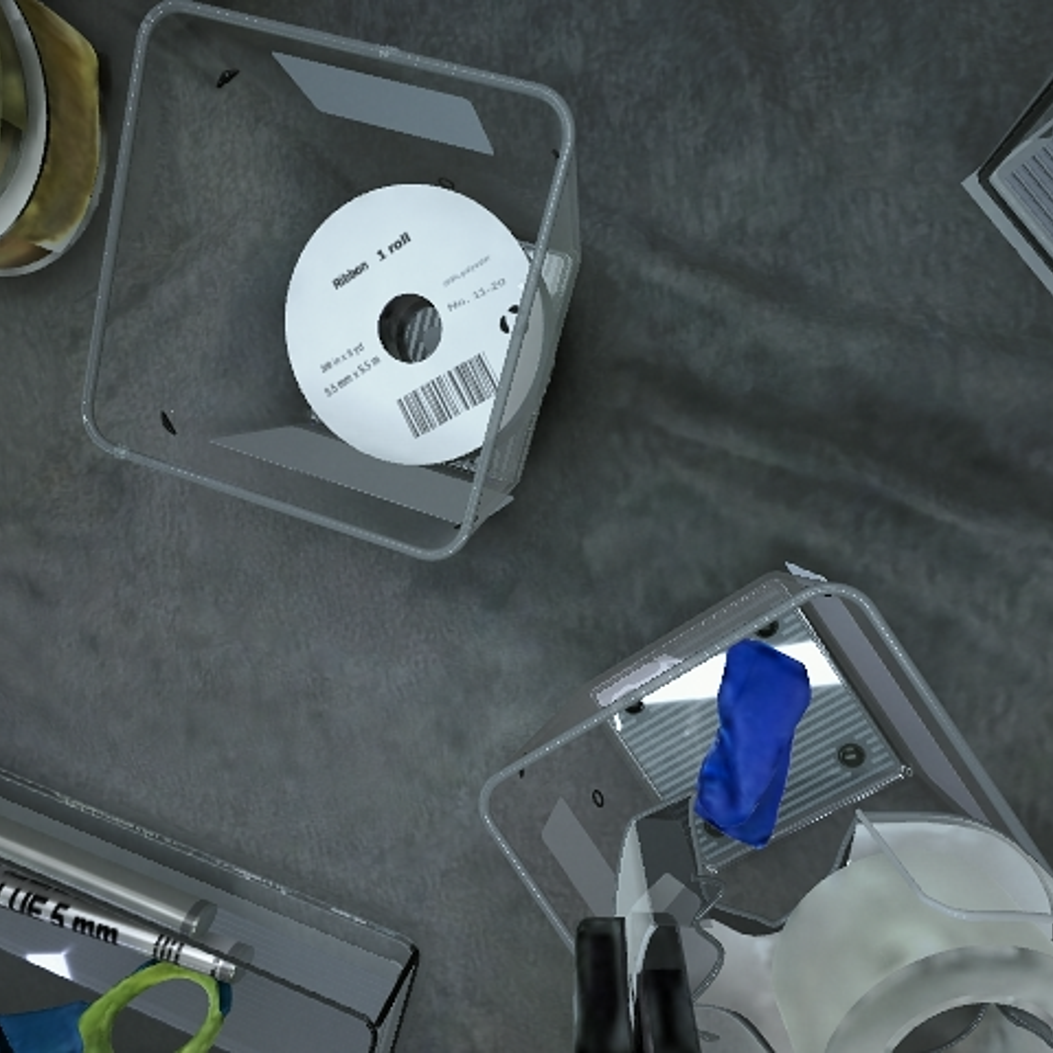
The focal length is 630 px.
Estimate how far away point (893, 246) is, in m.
0.185
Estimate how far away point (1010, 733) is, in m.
0.200
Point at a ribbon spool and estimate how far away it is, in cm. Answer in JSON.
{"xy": [62, 77], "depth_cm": 20.7}
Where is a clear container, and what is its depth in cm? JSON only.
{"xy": [200, 150], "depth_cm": 15.5}
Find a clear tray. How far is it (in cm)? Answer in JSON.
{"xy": [341, 981], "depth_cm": 22.2}
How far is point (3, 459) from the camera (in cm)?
24.7
